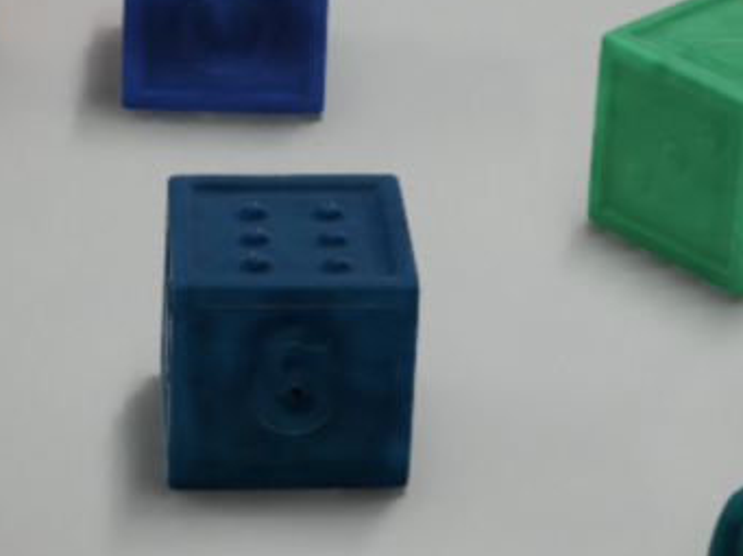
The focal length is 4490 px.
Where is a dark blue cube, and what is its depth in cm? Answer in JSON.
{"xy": [334, 288], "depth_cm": 99.5}
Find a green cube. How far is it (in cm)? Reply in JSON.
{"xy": [696, 164], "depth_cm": 110.6}
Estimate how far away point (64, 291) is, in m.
1.10
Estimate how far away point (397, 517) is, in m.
1.01
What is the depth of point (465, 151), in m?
1.17
